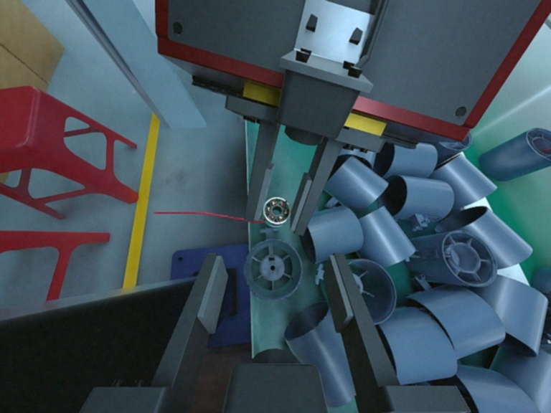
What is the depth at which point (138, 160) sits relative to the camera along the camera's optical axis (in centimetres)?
101.0

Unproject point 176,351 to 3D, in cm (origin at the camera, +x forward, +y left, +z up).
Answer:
(7.2, 4.2, -6.2)

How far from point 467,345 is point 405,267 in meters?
0.08

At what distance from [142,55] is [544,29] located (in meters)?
1.27

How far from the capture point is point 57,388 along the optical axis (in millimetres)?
130

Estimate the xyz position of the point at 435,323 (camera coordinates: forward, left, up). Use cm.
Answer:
(15.1, -14.3, -10.5)

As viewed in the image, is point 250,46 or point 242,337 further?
point 242,337

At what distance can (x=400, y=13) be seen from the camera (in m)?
0.07

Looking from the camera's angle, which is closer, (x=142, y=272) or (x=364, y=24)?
(x=364, y=24)

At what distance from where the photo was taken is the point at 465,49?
0.07 meters

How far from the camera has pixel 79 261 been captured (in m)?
0.82

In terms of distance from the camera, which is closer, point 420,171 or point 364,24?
point 364,24

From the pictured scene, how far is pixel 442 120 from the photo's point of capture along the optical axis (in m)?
0.08

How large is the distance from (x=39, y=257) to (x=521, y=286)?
1537 millimetres

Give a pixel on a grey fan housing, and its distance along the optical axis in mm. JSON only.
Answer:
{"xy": [431, 198], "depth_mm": 185}

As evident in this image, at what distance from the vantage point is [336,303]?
0.10 meters

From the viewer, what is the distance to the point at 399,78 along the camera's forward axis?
2.85 inches

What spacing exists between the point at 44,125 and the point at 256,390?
3.472 ft

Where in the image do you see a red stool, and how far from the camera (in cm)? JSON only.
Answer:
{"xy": [24, 112], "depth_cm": 58.3}
